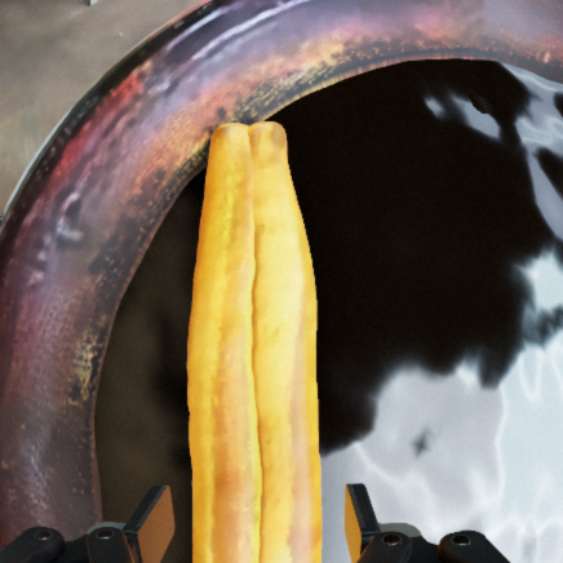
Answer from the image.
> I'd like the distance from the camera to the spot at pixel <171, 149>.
21.0 cm
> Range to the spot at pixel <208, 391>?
17.1 cm
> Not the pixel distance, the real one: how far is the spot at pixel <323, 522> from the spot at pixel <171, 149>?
20.6 cm
